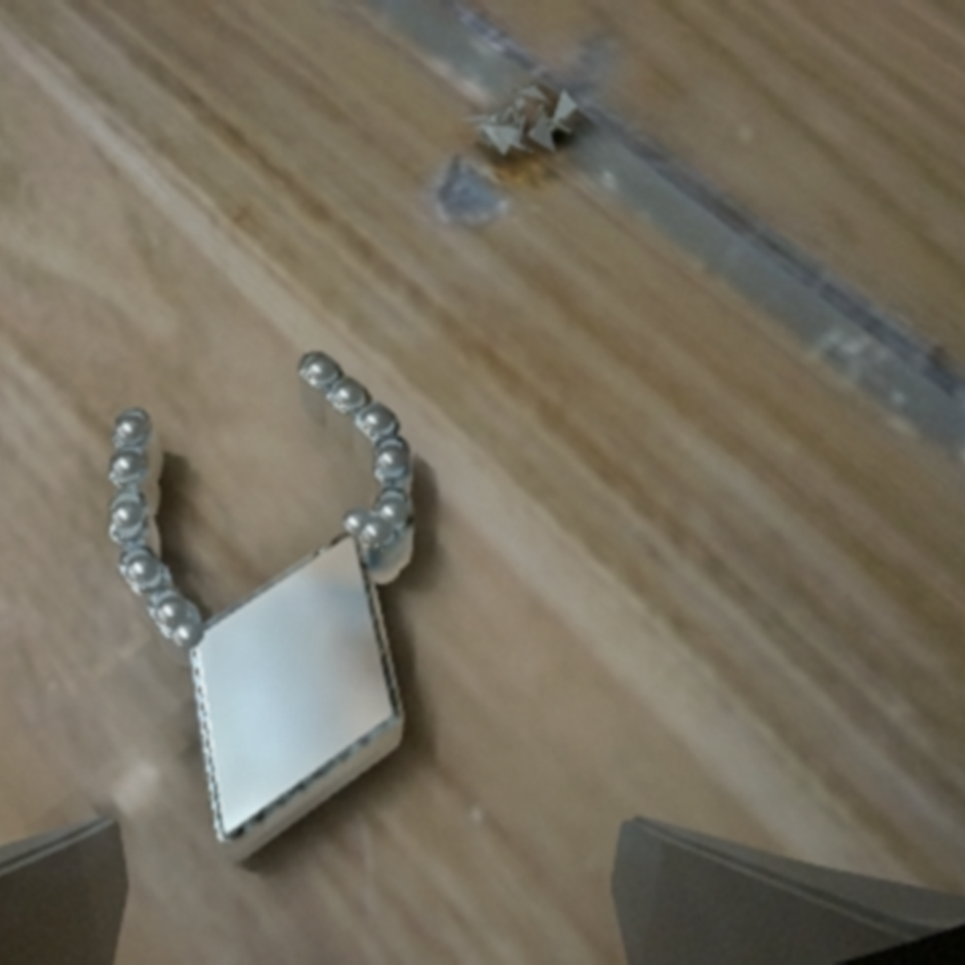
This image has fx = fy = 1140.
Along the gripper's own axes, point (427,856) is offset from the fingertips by 1 cm to the right, 4 cm down and 3 cm forward.
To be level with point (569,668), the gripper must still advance 6 cm.
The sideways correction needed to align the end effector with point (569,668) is 3 cm to the right.
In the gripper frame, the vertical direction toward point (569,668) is down.
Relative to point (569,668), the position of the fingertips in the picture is lower.
